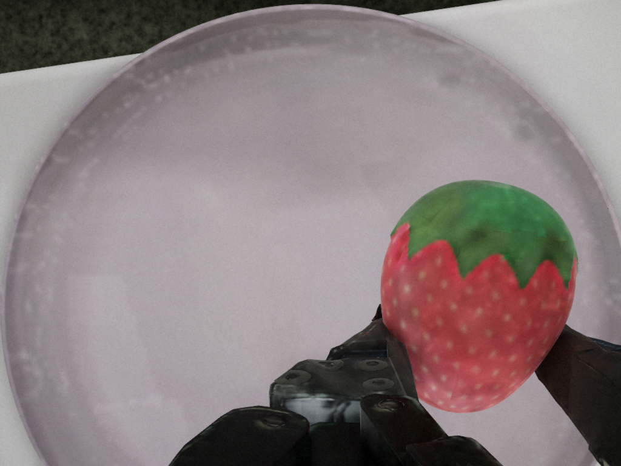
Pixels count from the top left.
Measured from the camera, the farther of the strawberry at (486, 304) and the surface at (258, 355) is the surface at (258, 355).
Relative to the camera, the surface at (310, 134) sits at a depth of 12 in.
Along the camera's viewing axis, the surface at (620, 190) is 12 in out.
As for the surface at (262, 238) and the surface at (492, 375), the farther away is the surface at (262, 238).
